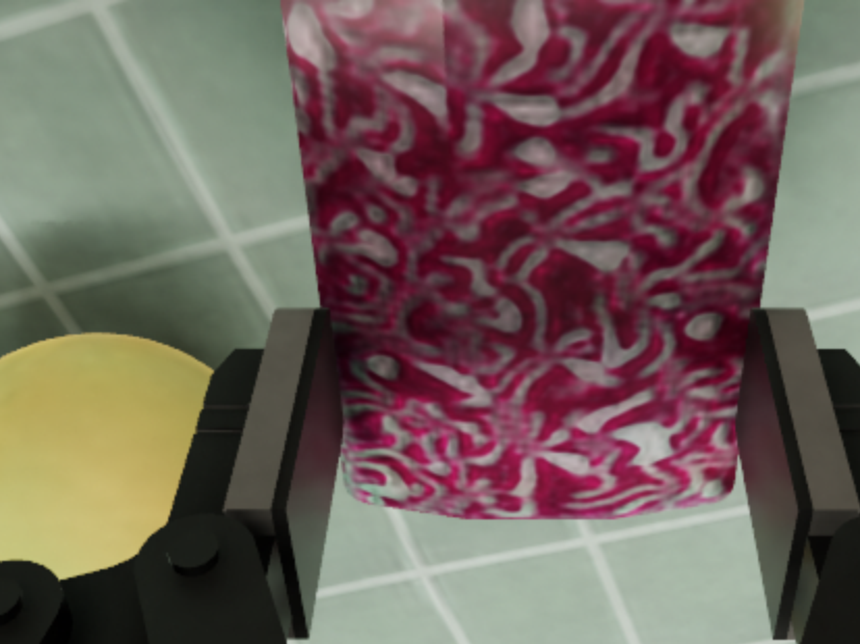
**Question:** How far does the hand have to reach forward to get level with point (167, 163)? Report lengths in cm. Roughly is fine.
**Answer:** 6 cm.

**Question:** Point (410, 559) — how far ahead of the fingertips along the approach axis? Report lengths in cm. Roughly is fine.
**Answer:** 6 cm.

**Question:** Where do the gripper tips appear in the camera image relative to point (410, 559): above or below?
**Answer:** Above.

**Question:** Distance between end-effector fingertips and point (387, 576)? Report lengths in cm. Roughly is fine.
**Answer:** 13 cm.

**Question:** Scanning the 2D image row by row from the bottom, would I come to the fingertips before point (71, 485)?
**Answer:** No.

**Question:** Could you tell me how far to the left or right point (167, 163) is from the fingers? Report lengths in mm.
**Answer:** Left: 62 mm.

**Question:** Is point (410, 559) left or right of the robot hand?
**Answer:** Left.

